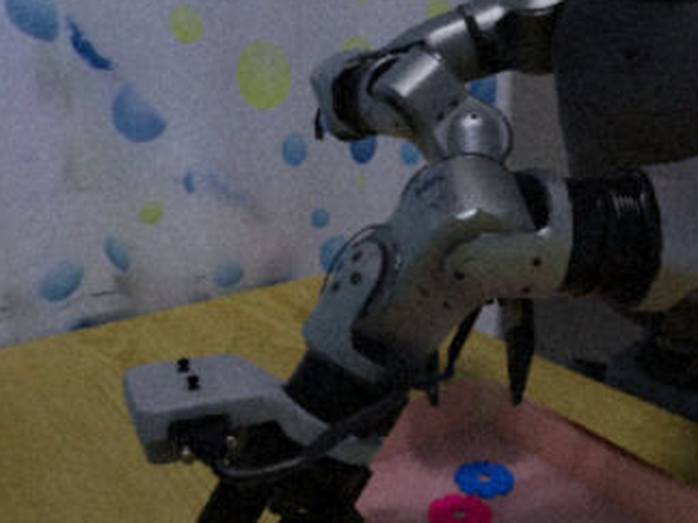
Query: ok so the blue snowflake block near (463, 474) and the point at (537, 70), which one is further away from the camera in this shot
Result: the point at (537, 70)
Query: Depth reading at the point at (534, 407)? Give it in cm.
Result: ~51.2 cm
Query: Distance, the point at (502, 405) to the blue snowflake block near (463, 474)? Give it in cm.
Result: ~7.5 cm
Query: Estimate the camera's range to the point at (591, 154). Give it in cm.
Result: ~57.4 cm
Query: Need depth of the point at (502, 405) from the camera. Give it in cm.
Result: ~54.0 cm
